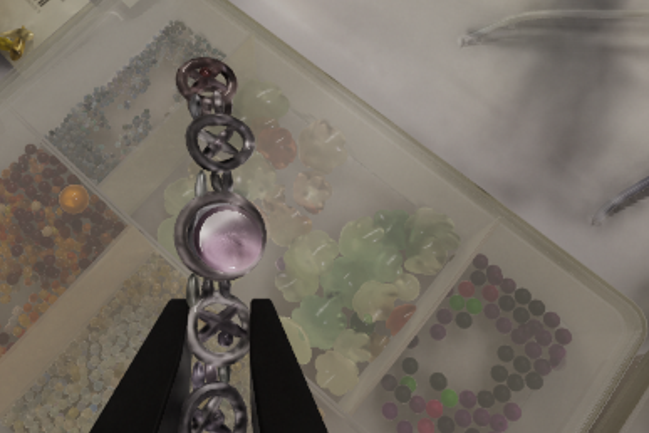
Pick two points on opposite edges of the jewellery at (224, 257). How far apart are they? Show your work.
True size ≈ 1.6 cm
Endpoints: (179, 257), (261, 257)
Size in pixels = 261 - 179 = 82 px
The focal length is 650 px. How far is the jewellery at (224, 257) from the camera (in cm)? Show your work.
Depth = focal length · true size / size in pixels = 650 · 1.6 / 82 = 12.7 cm
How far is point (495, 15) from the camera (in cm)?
23.6
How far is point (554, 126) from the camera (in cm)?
21.9
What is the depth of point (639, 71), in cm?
22.6
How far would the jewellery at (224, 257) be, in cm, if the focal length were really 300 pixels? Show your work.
Depth = focal length · true size / size in pixels = 300 · 1.6 / 82 = 5.9 cm
